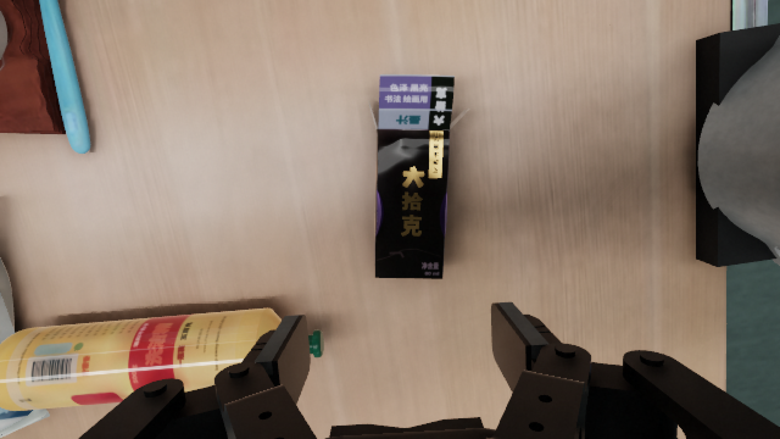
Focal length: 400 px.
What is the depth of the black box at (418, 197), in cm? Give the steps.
Real size ≈ 14.1 cm
Edge pixels: (418, 74), (418, 277)
Size in pixels = 277 - 74 = 203 px
Distance = focal length * real size / size in pixels = 400 * 14.1 / 203 = 27.8 cm
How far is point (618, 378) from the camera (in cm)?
10.0
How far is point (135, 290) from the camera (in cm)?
32.9
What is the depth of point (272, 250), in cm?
32.4
